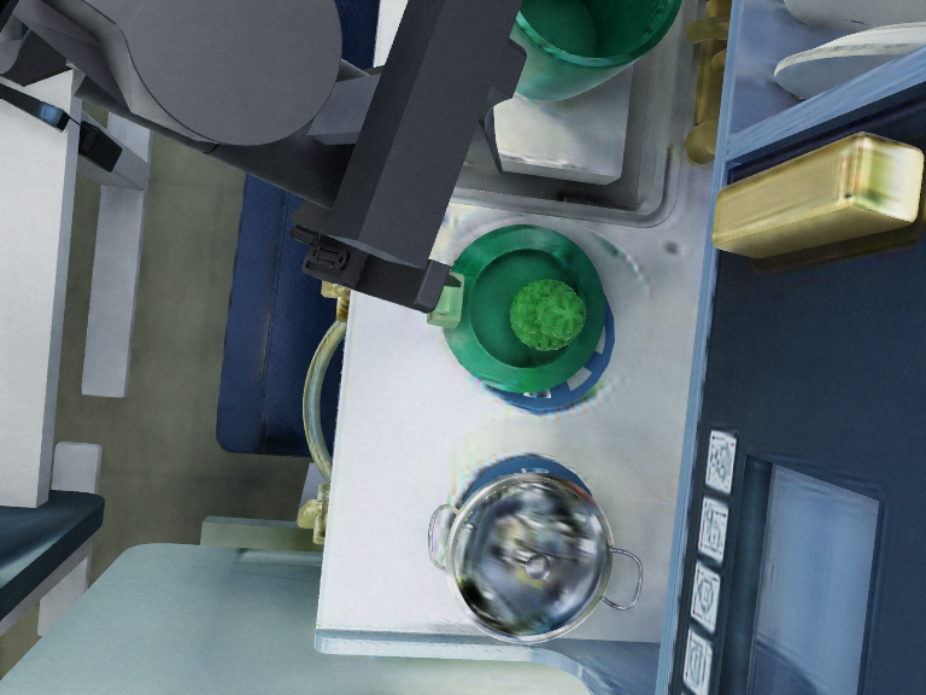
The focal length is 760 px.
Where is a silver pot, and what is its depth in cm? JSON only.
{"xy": [496, 485], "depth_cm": 44.0}
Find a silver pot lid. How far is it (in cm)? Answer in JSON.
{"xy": [540, 588], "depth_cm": 44.0}
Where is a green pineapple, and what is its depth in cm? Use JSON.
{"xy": [537, 317], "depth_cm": 41.8}
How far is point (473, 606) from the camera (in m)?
0.439
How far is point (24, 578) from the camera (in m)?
0.454
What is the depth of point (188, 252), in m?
1.306
